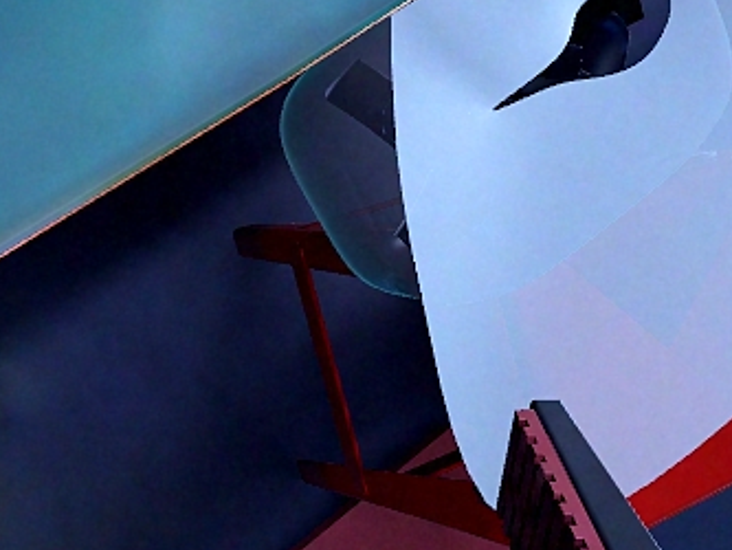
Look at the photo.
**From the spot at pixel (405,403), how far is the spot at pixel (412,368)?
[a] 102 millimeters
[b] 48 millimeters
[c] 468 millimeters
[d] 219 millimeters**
b

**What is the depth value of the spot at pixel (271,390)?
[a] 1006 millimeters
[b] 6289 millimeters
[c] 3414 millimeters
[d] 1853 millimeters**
a

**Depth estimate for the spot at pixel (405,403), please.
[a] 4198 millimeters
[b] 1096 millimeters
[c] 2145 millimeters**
b

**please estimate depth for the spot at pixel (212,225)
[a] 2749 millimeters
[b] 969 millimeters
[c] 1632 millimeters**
b

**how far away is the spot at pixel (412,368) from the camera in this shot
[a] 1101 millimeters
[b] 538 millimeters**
a

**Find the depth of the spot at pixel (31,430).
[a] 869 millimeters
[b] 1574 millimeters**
a

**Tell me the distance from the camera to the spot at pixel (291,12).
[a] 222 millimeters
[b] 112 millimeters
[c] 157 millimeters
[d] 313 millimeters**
a

